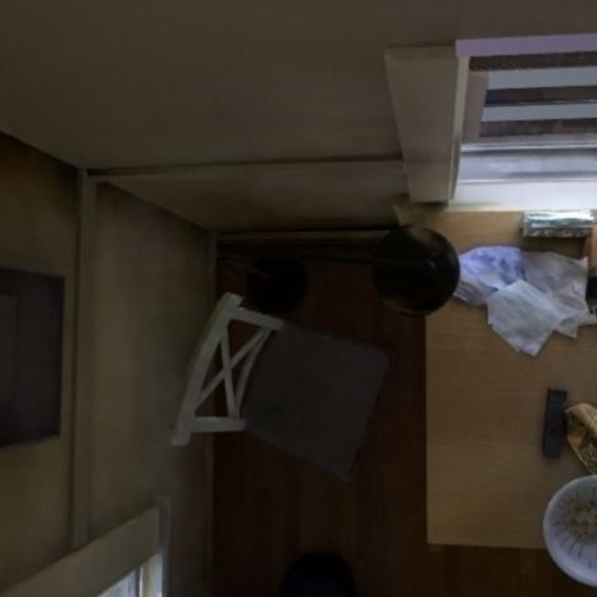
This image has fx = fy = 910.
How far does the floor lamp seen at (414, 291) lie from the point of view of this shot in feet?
6.4
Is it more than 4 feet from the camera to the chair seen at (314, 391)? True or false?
True.
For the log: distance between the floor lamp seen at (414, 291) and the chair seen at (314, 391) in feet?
3.2
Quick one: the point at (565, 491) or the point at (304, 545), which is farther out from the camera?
point at (304, 545)
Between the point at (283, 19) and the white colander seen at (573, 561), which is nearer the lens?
point at (283, 19)
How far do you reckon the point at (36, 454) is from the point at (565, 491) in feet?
4.2
